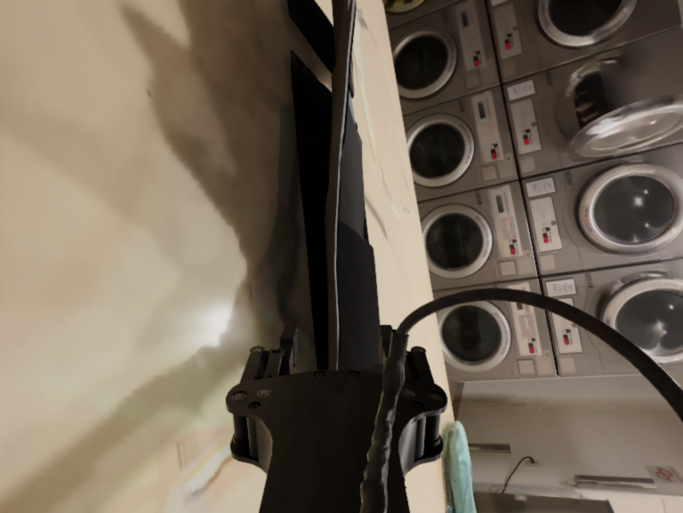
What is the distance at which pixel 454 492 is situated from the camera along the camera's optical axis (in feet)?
2.156

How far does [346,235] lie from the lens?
35.9cm

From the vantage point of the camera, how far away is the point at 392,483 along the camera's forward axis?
0.366 ft

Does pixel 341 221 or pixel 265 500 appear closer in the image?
pixel 265 500

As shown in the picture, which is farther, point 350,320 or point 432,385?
point 350,320

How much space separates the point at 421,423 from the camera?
144mm

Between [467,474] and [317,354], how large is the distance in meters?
0.563

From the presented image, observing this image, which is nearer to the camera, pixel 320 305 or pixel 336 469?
pixel 336 469

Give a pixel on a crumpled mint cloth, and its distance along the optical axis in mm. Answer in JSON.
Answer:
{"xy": [461, 484], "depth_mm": 666}

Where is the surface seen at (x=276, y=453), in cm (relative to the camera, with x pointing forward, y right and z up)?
(12.2, -2.2, -6.5)

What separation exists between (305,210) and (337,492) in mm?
250

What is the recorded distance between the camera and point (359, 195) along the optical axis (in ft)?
1.415

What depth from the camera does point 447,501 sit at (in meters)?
0.666

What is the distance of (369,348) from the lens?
0.382 metres

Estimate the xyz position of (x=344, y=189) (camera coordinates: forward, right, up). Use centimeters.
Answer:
(34.7, 0.3, 6.3)

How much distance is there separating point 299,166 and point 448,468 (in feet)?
2.048

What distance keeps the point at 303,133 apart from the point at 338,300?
19.4cm

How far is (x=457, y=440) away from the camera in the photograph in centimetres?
71.3
